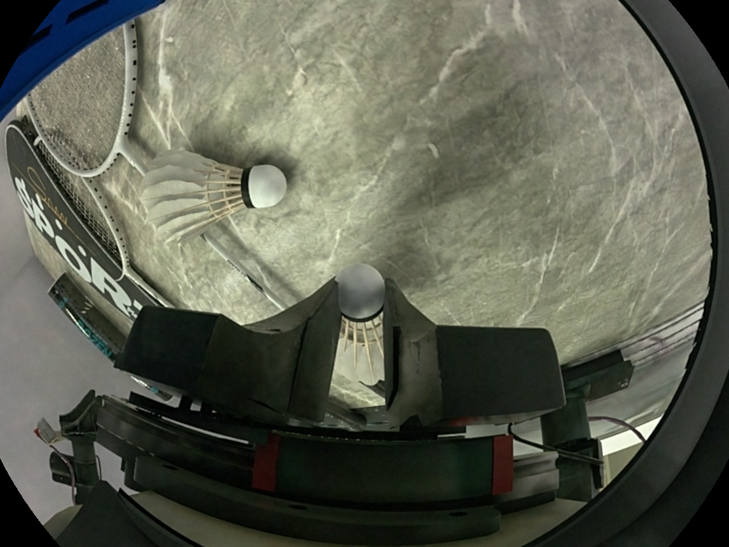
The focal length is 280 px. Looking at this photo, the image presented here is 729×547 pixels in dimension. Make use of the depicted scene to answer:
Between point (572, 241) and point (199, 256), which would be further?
point (199, 256)

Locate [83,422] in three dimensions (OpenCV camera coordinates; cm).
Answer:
(-55.6, 29.4, 29.9)

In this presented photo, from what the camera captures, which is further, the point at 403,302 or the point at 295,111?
the point at 295,111

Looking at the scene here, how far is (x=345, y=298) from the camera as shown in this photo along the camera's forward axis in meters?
0.131

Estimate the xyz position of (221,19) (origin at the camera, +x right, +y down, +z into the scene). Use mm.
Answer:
(-82, -146, 100)

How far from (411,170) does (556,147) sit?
0.088 metres

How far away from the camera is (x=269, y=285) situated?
24.4 centimetres

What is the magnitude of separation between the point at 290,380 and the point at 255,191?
116 mm

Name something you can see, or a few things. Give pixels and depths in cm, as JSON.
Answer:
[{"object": "black shuttlecock tube", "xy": [110, 339], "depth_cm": 42.4}, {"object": "badminton racket", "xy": [123, 140], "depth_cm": 14.5}]

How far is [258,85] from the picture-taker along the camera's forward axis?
0.129 meters

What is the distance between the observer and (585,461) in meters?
0.165

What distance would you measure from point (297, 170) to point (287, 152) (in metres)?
0.013

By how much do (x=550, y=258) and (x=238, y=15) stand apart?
10.00 inches

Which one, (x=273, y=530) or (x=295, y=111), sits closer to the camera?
(x=273, y=530)

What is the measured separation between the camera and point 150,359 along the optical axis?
0.034 meters

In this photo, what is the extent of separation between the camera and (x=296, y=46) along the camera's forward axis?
11.2 centimetres

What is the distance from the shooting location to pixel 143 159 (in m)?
0.170

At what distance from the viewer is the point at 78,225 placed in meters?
0.222
